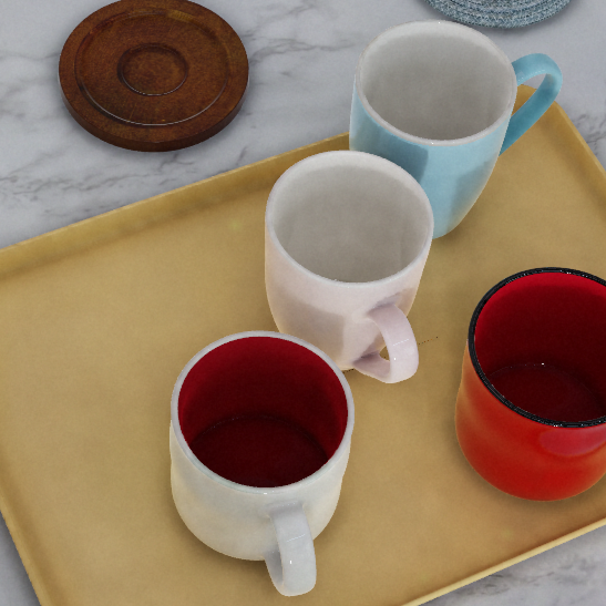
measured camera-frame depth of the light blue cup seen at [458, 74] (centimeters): 96.8
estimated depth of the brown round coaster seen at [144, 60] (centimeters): 104.8
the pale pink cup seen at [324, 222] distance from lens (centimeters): 93.4
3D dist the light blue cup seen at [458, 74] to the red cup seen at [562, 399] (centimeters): 18.2
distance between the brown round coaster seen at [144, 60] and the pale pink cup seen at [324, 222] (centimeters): 18.2
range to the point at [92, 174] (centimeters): 100.9
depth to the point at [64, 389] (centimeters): 92.7
